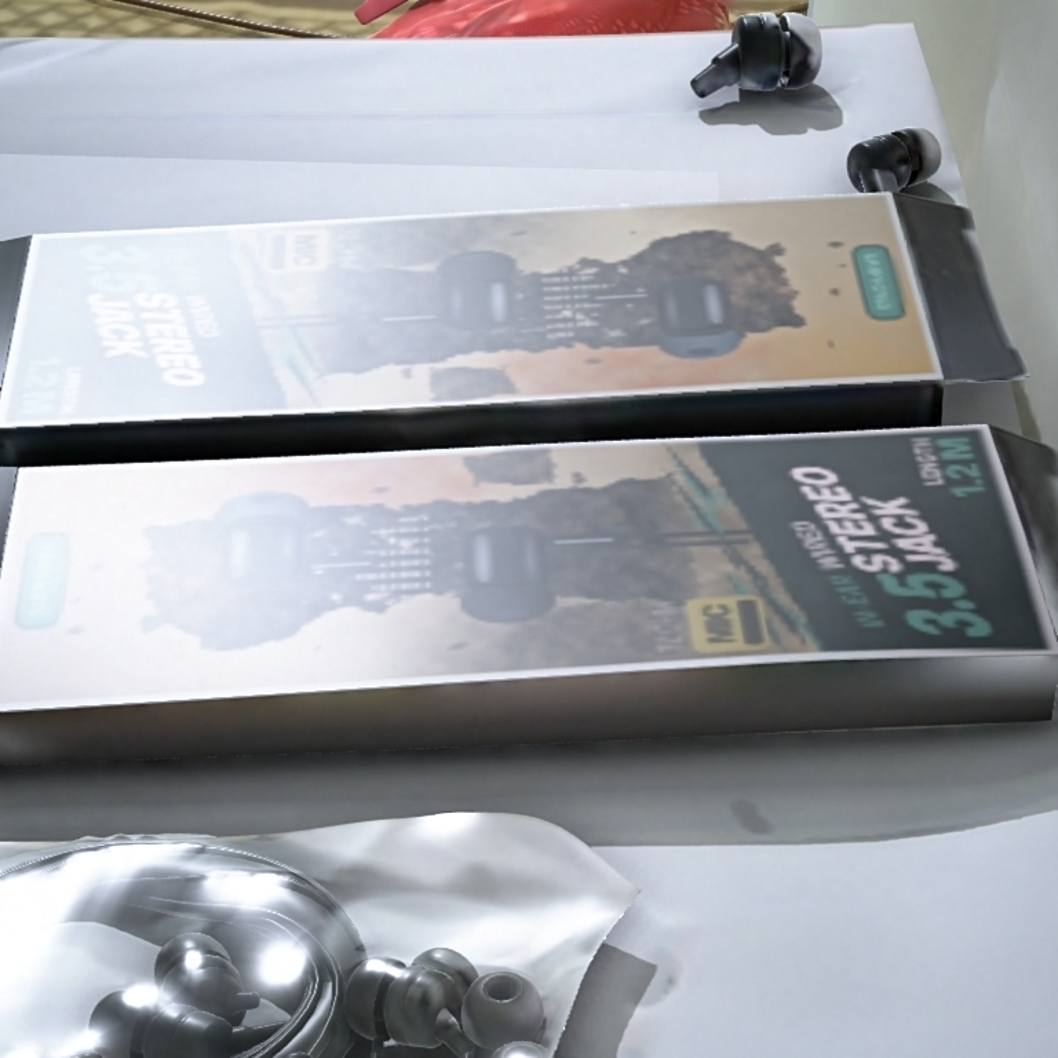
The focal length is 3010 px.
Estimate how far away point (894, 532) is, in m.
0.529
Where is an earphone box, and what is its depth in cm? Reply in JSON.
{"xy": [411, 655], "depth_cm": 50.5}
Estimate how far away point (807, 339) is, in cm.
57.8
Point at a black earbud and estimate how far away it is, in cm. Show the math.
Location: (790, 42)
Edge pixels: (713, 57), (822, 46)
Size in the image = sqrt((822 - 713)^2 + (57 - 46)^2) = 110 px
Physical size: about 2.5 cm
Distance = focal length * physical size / size in the image = 3010 * 2.5 / 110 = 68.4 cm
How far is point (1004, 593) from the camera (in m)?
0.515
